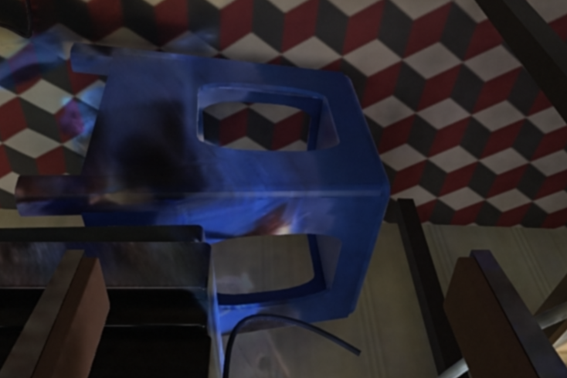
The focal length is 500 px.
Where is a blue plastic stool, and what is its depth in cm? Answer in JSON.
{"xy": [142, 182], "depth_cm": 59.2}
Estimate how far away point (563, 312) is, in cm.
30.2
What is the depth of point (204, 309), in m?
0.477
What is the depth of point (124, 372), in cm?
44.4
